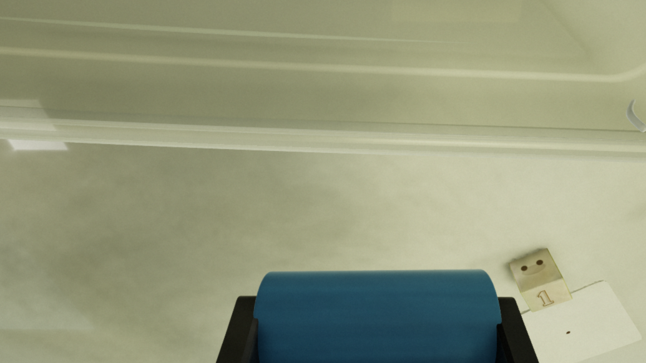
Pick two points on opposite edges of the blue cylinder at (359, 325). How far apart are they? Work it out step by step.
True size ~ 5.6 cm
Edges: (258, 326), (497, 324)
Size in the image = sqrt((497 - 258)**2 + (326 - 324)**2) = 239 px
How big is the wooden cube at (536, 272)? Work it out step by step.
True size ~ 4.1 cm
Edges: (529, 254), (550, 306)
Size in the image = sqrt((550 - 529)**2 + (306 - 254)**2) = 56 px
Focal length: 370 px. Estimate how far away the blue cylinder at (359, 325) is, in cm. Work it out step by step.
Distance = focal length * true size / size in the image = 370 * 5.6 / 239 = 8.7 cm
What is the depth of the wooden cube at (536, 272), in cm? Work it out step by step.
Distance = focal length * true size / size in the image = 370 * 4.1 / 56 = 27.1 cm
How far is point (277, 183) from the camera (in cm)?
23.9
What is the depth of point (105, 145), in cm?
22.0
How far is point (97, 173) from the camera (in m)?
0.233
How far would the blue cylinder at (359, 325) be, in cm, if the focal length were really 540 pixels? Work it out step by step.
Distance = focal length * true size / size in the image = 540 * 5.6 / 239 = 12.7 cm
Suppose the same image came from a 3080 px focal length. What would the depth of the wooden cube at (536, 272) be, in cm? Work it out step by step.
Distance = focal length * true size / size in the image = 3080 * 4.1 / 56 = 225.5 cm
